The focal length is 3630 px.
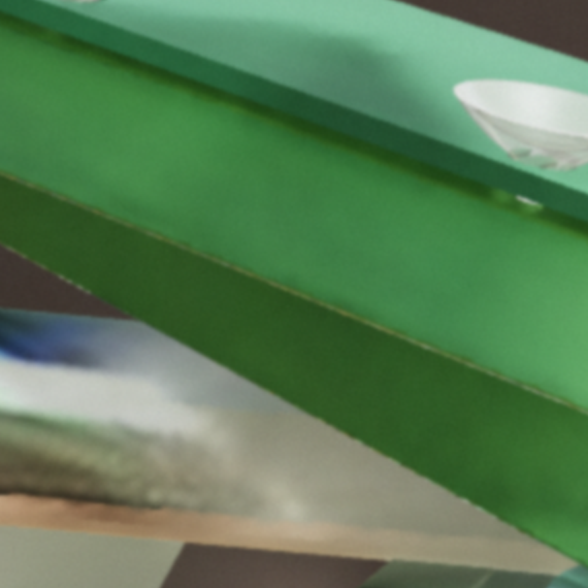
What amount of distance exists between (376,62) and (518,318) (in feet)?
0.304

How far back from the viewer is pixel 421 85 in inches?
32.33

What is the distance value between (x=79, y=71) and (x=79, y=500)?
13.7cm

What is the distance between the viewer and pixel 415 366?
84.1cm

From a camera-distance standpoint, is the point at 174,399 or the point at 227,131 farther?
the point at 174,399

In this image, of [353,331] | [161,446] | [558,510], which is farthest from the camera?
[161,446]

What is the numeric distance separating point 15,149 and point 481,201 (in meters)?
0.130

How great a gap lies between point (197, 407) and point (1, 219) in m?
0.087

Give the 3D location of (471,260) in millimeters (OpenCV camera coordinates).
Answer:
(38, -7, 776)

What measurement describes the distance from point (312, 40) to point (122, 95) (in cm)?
4.9

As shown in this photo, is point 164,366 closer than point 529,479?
No

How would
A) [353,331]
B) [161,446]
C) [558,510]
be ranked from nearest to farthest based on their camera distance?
[558,510] → [353,331] → [161,446]

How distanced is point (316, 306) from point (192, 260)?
0.049 m

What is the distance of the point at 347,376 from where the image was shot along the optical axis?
2.820 feet

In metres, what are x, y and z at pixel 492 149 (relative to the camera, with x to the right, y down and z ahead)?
(0.042, -0.031, 0.775)

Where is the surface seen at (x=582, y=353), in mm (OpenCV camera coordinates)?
(61, 13, 761)

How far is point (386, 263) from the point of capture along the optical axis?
0.789 metres

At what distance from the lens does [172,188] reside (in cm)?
82.3

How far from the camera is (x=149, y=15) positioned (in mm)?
842

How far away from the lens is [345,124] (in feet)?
2.590

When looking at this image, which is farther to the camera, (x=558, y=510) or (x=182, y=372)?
(x=182, y=372)

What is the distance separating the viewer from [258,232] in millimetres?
809

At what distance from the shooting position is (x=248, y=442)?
3.023 ft
